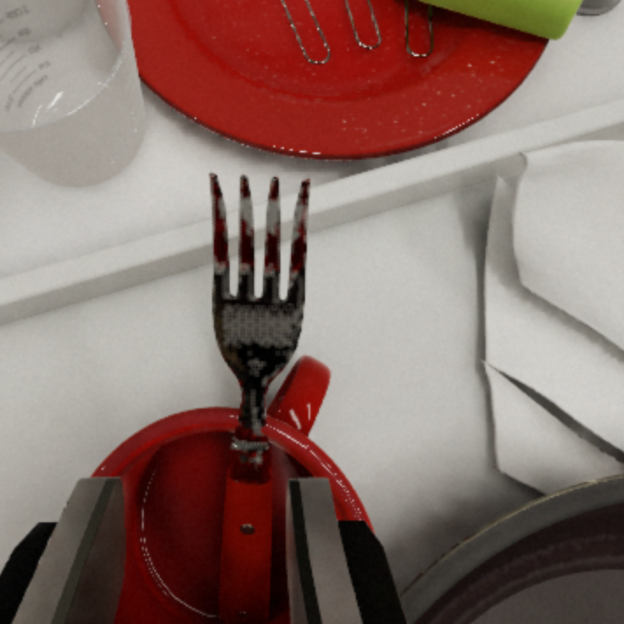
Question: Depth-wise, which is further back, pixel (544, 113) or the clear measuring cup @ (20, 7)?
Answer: pixel (544, 113)

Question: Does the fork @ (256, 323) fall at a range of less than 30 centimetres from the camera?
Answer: yes

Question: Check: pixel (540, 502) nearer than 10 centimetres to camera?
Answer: no

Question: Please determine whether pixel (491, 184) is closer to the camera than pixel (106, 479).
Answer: no

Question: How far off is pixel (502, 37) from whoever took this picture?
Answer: approx. 26.7 centimetres

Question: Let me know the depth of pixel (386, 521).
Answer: approx. 24.4 centimetres

